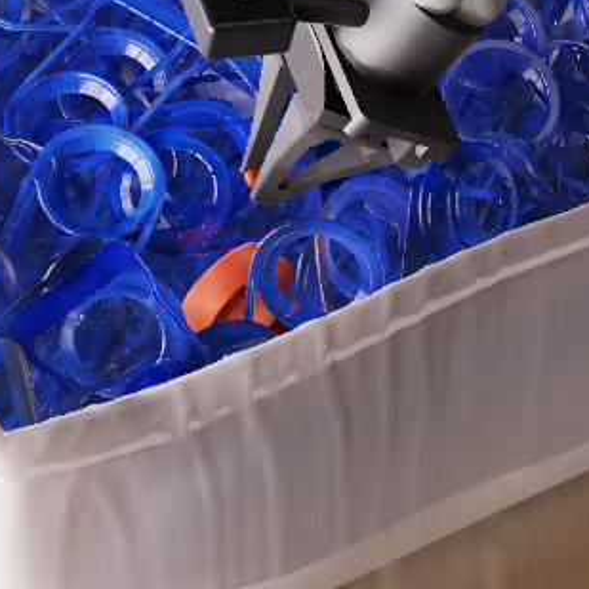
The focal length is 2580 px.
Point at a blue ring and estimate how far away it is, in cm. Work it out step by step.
Pixel: (151, 164)
Edge pixels: (23, 182), (165, 192)
Size in pixels = √((165 - 23)² + (192 - 182)²) = 142 px
True size ≈ 7.0 cm
Distance = focal length · true size / size in pixels = 2580 · 7.0 / 142 = 127.2 cm
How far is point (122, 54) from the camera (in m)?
1.33
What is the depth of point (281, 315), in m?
1.24
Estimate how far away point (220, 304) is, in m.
1.24
